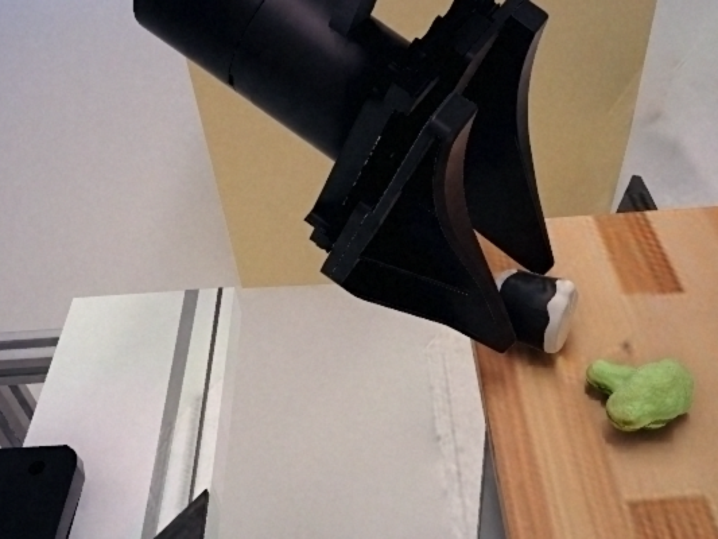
nearer to lens (pixel (691, 270) / the green broccoli at (667, 390)) - the green broccoli at (667, 390)
farther object (pixel (22, 430) | pixel (493, 93)) - pixel (22, 430)
pixel (691, 270) to the green broccoli at (667, 390) dist - 11 cm
pixel (559, 244) vs pixel (589, 382) nearer camera - pixel (589, 382)
